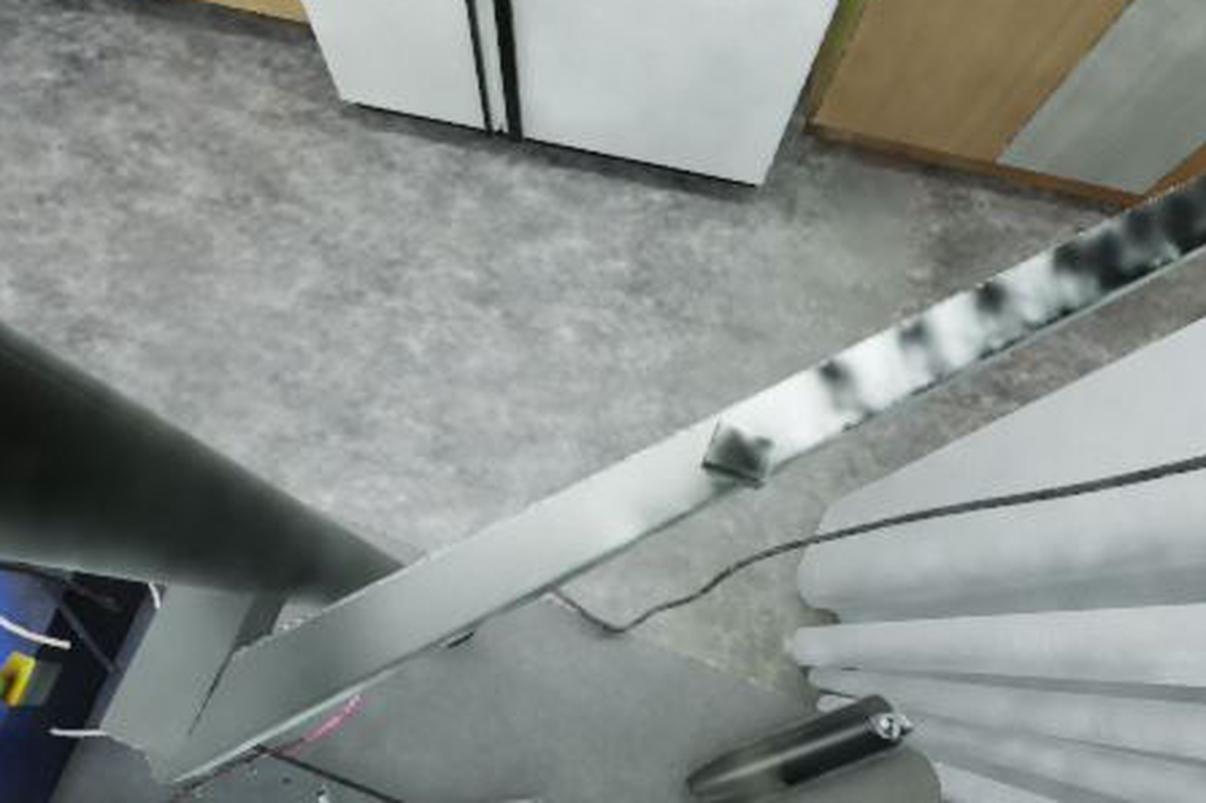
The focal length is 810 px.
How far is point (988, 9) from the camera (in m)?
1.267
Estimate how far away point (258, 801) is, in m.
0.547
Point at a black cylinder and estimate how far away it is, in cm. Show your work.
Location: (774, 752)
Edges: (692, 794), (902, 714)
Apparent span = √((902 - 692)² + (794 - 714)²) = 225 px
Actual span ≈ 15.0 cm
Distance from the camera = focal length · actual span / apparent span = 810 · 15.0 / 225 = 54.0 cm
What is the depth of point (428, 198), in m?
1.678
